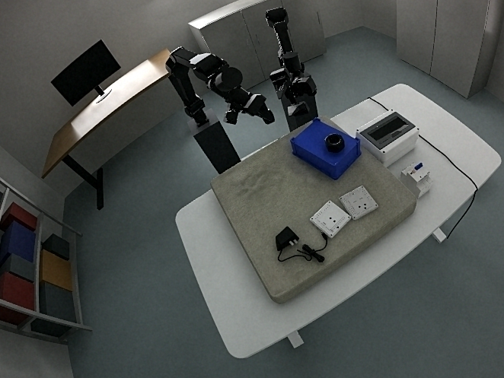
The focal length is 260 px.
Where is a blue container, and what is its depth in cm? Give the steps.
Pixel: (305, 143)
Endpoints: (301, 131), (353, 163)
Span in pixels = √((353 − 301)² + (163 − 131)²) = 61 px
Physical span ≈ 19.9 cm
Distance = focal length × physical span ÷ span in pixels = 260 × 19.9 ÷ 61 = 84.8 cm
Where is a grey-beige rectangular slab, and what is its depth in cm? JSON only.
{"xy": [263, 185], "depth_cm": 82.8}
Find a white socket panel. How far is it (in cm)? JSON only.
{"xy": [357, 208], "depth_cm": 69.3}
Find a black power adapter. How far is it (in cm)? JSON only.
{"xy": [281, 240], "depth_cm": 68.3}
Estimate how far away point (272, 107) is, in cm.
217.6
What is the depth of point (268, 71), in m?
2.31
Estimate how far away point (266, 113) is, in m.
0.71
